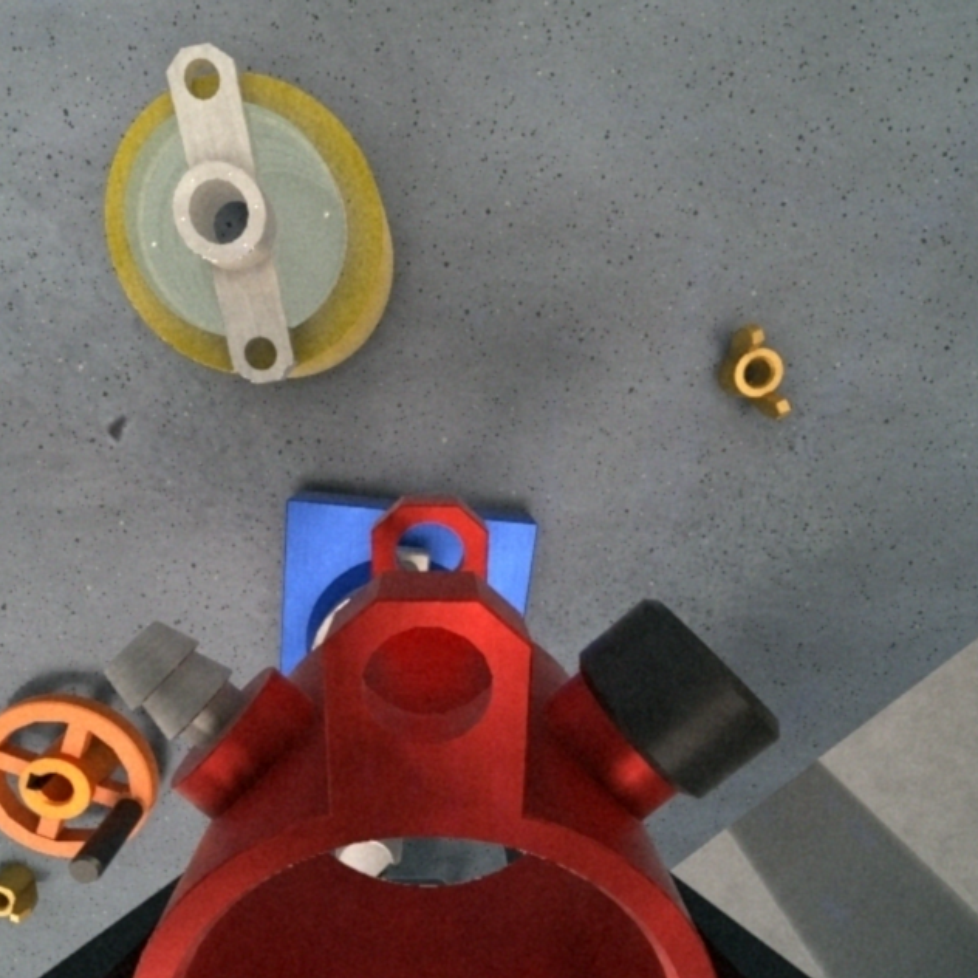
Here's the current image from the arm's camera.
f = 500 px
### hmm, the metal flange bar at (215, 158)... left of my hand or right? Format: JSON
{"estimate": "left"}

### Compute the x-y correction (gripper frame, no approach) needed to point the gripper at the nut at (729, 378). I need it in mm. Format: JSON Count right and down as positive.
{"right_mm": 140, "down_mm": -115}

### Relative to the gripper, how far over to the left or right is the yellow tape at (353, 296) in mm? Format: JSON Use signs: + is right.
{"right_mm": -31}

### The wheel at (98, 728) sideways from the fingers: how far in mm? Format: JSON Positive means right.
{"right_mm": -173}

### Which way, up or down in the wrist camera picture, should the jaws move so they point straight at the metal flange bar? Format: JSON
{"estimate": "up"}

